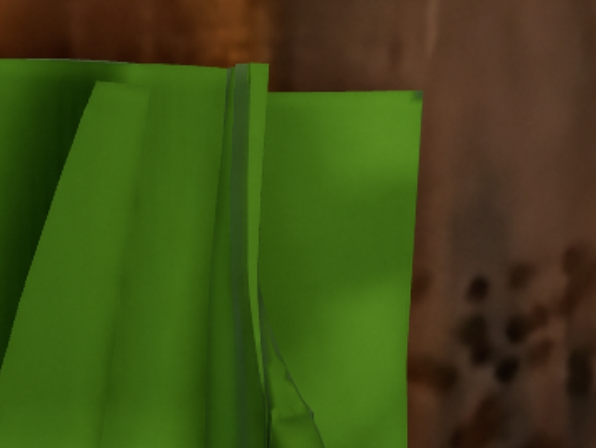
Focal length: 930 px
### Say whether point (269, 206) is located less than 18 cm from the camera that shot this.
No

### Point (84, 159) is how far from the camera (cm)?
21 cm

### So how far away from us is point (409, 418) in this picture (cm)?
26 cm

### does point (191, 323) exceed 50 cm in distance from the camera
No

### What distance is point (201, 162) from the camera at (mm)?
215 mm

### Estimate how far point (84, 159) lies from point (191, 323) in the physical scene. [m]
0.05 m

